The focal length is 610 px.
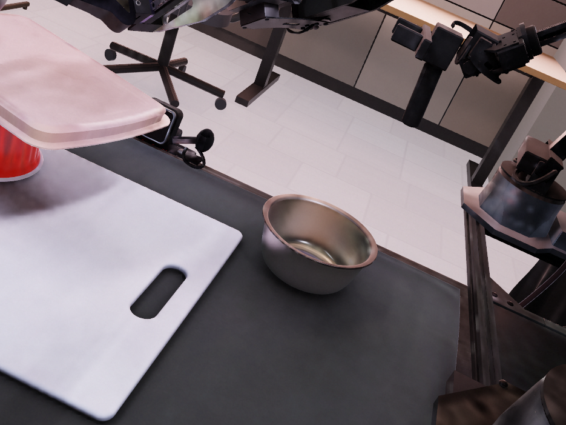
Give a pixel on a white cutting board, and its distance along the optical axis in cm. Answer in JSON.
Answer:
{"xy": [39, 236], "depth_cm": 51.3}

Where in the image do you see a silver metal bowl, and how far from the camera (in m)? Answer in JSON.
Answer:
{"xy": [302, 251], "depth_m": 0.650}

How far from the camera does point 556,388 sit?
16.03 inches

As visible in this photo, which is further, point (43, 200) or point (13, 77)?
point (43, 200)

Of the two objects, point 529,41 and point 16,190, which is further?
point 529,41

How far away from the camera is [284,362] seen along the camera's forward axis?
0.501 m

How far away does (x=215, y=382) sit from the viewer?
457mm

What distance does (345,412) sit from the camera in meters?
0.478

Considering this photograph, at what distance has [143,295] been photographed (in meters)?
0.509

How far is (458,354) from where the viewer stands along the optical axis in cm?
60.0

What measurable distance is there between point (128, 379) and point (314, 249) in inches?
11.27

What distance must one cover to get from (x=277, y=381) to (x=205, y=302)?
0.096 meters

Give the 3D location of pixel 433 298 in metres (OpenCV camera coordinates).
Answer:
(0.166, 0.095, 0.671)

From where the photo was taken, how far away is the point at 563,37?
30.82 inches

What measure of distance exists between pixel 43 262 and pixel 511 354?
0.466 m

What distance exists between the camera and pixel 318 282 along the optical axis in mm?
571

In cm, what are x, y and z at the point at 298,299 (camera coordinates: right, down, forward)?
(1.5, 8.3, 58.2)

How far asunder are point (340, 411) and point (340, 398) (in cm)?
1.4

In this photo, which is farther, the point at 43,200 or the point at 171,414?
the point at 43,200
